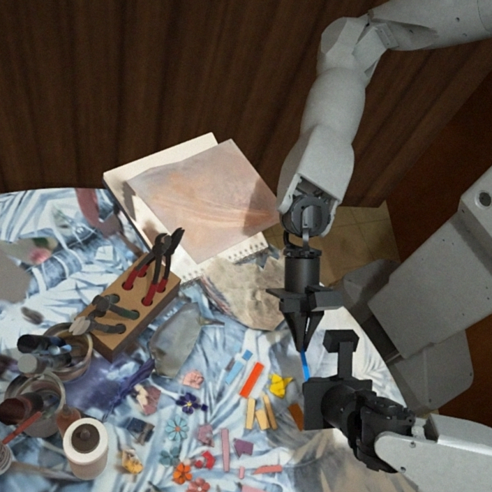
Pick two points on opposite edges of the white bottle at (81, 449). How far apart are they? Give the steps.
Physical size ≈ 5.5 cm
Opposite edges: (63, 449), (107, 449)
Size in pixels = 107 − 63 = 44 px
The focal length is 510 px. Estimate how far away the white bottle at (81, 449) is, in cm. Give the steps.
Depth = focal length × physical size ÷ size in pixels = 510 × 5.5 ÷ 44 = 63.8 cm
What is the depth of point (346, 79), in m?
0.898
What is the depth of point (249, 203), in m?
1.080
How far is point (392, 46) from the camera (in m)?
0.969
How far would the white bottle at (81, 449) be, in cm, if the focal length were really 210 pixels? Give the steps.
Depth = focal length × physical size ÷ size in pixels = 210 × 5.5 ÷ 44 = 26.2 cm
